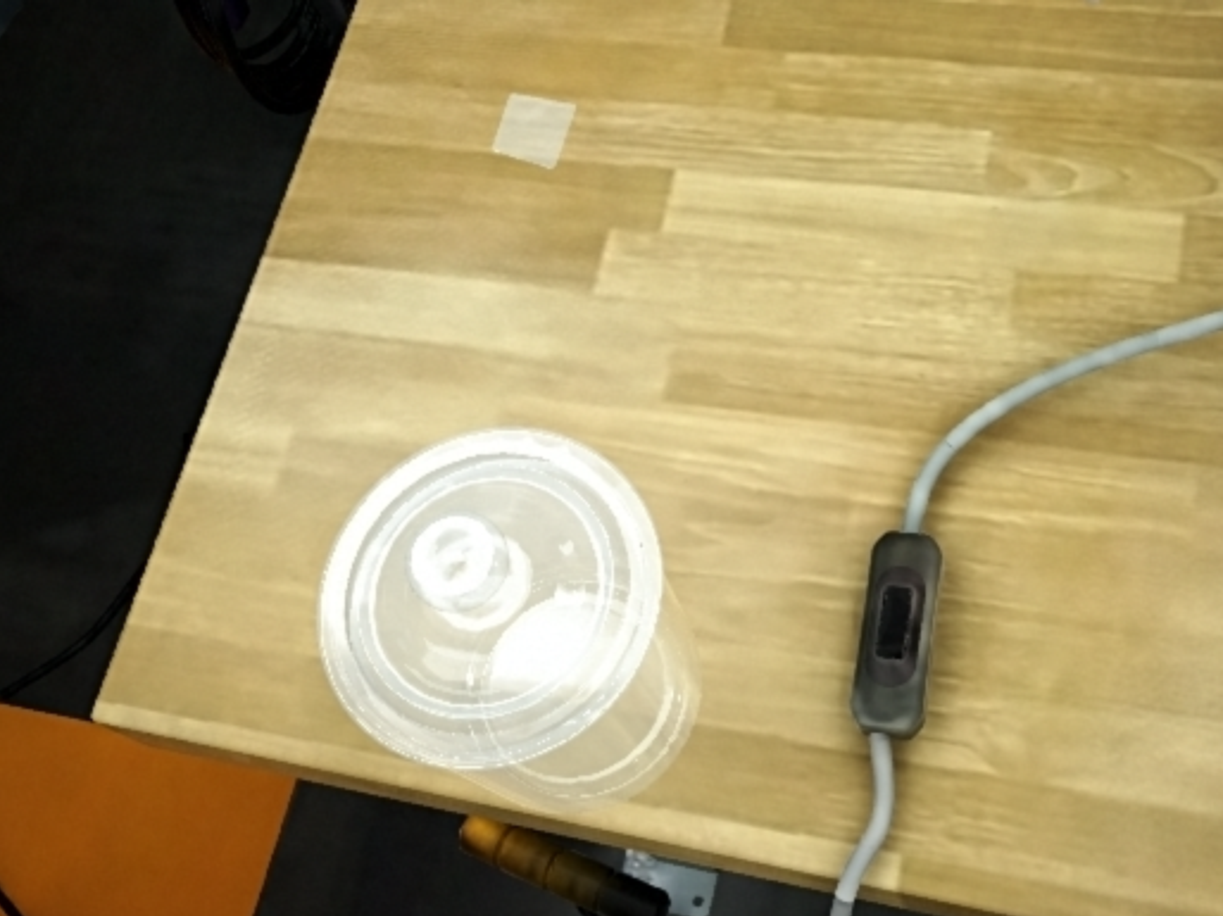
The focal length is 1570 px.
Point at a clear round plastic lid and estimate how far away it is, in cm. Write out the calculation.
Location: (465, 548)
Endpoints: (360, 727), (618, 470)
Span in the image = sqrt((618 - 360)**2 + (727 - 470)**2) = 364 px
True span ~ 9.3 cm
Distance = focal length * true span / span in the image = 1570 * 9.3 / 364 = 40.1 cm
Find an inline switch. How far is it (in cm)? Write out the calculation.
Location: (912, 595)
Endpoints: (884, 732), (913, 533)
Span in the image = sqrt((913 - 884)**2 + (732 - 533)**2) = 201 px
True span ~ 6.2 cm
Distance = focal length * true span / span in the image = 1570 * 6.2 / 201 = 48.4 cm
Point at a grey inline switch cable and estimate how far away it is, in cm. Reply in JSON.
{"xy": [879, 741], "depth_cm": 46.1}
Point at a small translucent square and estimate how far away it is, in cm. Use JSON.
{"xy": [538, 124], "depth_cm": 58.2}
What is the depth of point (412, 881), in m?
1.246
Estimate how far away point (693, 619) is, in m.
0.498
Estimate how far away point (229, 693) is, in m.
0.519
